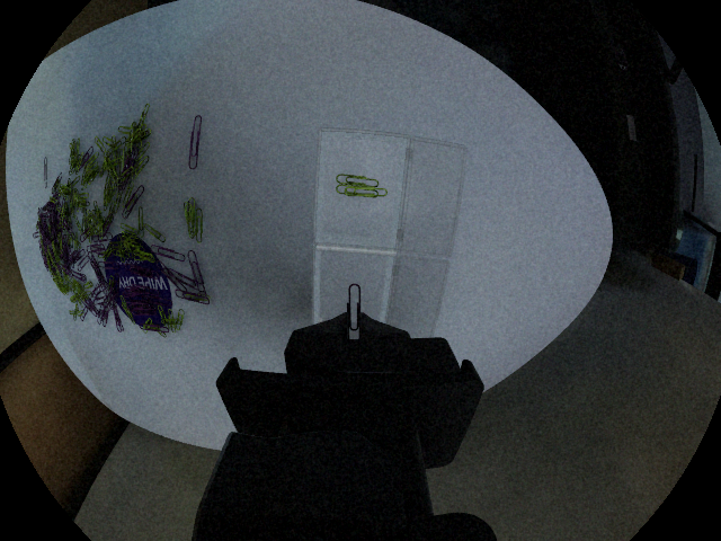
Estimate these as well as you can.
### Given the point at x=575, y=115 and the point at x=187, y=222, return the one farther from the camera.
The point at x=575, y=115

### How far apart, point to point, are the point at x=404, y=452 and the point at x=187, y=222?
~236 millimetres

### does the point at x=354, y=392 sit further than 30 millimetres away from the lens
Yes

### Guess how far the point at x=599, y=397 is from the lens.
~272 millimetres

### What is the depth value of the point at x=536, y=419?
~287 millimetres

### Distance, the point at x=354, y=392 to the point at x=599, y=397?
~476 millimetres

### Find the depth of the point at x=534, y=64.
~621 millimetres

